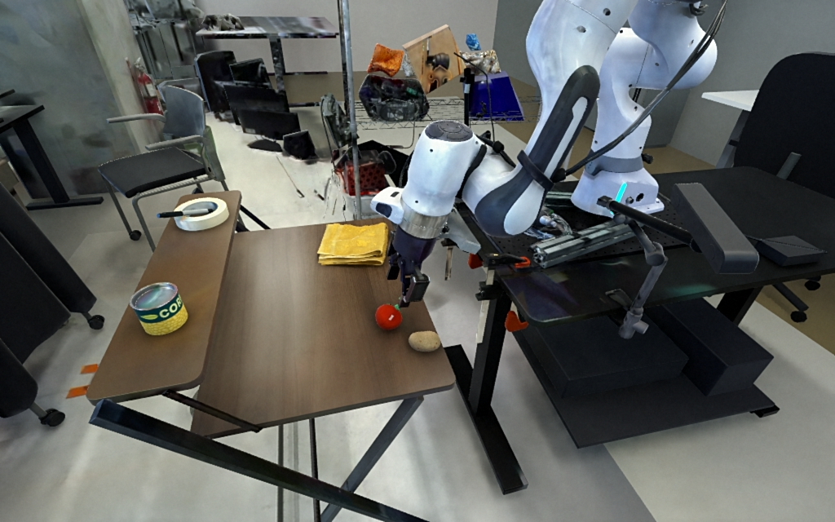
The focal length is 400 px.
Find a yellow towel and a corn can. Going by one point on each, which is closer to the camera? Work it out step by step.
Yellow towel: pixel (344, 243), depth: about 105.2 cm
Corn can: pixel (162, 306), depth: about 60.9 cm
Compare the depths: 60.9 < 105.2
Answer: corn can
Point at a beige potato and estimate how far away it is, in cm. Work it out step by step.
Position in the image: (426, 337)
Edge pixels: (408, 341), (440, 341)
Size in the image = 440 - 408 = 32 px
True size: about 6.1 cm
Depth = focal length * true size / size in the image = 400 * 6.1 / 32 = 76.2 cm
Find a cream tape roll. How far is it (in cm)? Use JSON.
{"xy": [191, 222], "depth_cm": 87.4}
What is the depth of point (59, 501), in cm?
119.9
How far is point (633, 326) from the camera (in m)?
0.795
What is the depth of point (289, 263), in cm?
101.4
